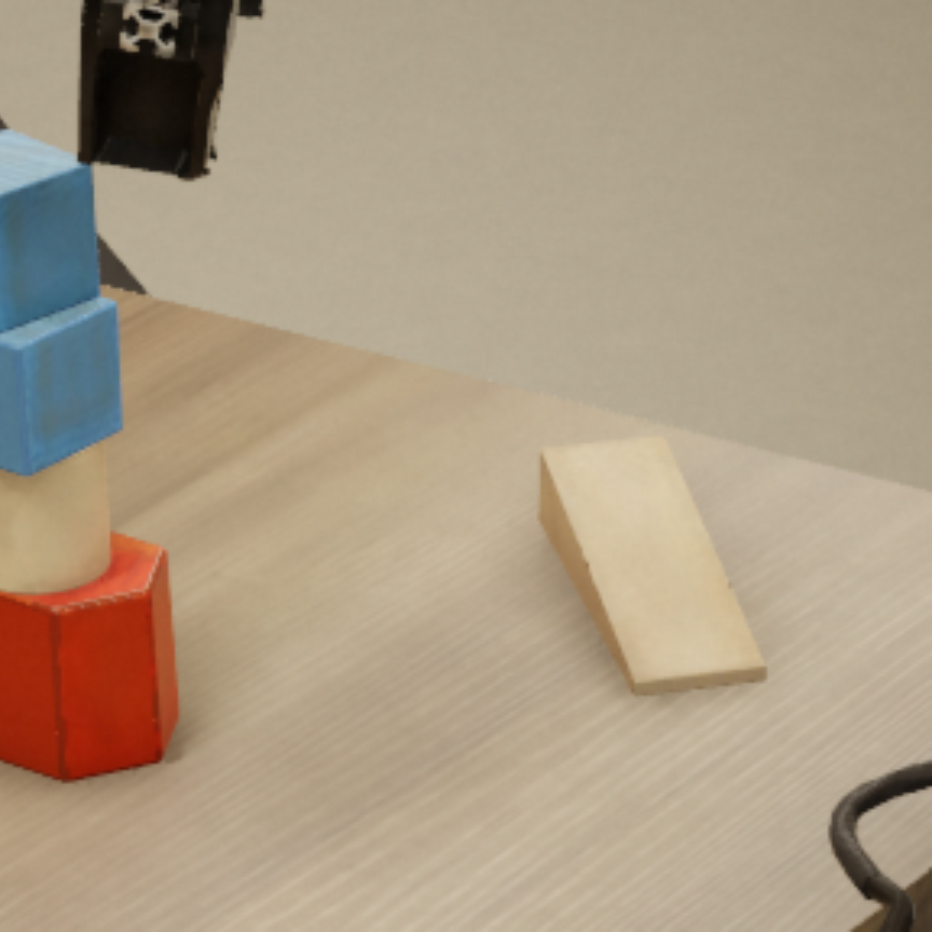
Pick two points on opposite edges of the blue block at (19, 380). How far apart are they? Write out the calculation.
Real span: about 3.0 cm
Edges: (16, 329), (27, 475)
Span in pixels = sqrt((27 - 16)^2 + (475 - 329)^2) = 146 px
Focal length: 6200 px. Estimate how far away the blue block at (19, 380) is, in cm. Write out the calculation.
Distance = focal length * real span / span in pixels = 6200 * 3.0 / 146 = 127.4 cm
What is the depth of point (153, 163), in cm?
118.2
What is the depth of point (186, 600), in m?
1.36
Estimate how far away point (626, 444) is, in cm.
137.8
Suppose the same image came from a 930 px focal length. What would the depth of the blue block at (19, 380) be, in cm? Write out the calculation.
Distance = focal length * real span / span in pixels = 930 * 3.0 / 146 = 19.1 cm
